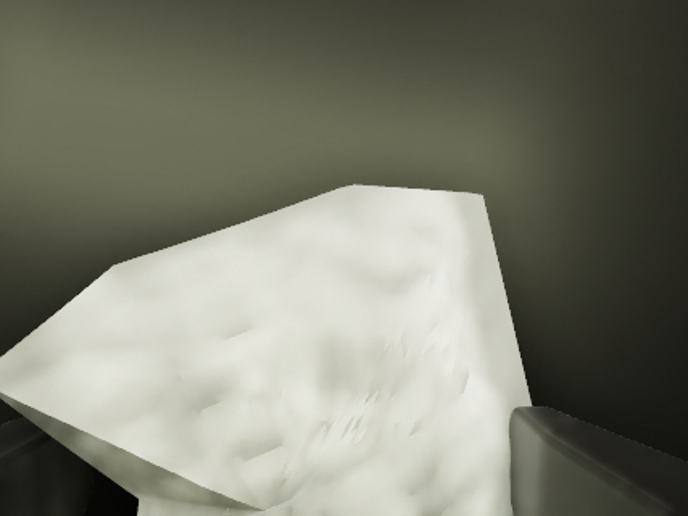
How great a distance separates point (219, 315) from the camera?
0.309ft

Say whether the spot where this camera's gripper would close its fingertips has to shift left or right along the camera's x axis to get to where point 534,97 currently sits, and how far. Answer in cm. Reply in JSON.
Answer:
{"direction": "right", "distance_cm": 3.6}

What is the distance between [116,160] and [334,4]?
0.04 metres

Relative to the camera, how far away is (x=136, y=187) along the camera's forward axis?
12.2 centimetres

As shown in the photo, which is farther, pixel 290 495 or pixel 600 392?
pixel 600 392

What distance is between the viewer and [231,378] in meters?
0.09

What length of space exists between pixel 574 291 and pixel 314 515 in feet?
0.17

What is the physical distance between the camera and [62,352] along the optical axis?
8.1 cm

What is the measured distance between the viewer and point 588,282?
0.12m

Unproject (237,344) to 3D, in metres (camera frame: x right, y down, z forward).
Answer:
(-0.012, 0.010, 0.094)

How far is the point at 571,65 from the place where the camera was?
0.13 meters

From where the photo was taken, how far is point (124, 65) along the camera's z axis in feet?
0.42

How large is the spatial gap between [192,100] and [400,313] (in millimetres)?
50

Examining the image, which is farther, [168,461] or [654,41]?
[654,41]

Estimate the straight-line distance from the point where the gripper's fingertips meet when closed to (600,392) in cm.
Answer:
4.7

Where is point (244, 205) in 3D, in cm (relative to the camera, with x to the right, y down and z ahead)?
(-1.5, -0.8, 12.2)

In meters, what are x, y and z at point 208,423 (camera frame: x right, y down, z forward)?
(-0.015, 0.018, 0.091)

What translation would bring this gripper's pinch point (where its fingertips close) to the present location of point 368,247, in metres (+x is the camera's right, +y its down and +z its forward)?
(0.009, -0.025, 0.004)

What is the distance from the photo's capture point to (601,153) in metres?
0.12

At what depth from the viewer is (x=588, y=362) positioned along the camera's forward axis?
117mm

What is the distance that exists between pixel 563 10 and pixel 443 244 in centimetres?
5.1

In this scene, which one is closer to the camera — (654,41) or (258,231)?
(258,231)

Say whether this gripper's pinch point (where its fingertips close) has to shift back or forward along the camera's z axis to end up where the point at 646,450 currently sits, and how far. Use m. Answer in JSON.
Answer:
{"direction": "back", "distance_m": 0.021}

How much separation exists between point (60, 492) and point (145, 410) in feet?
0.04
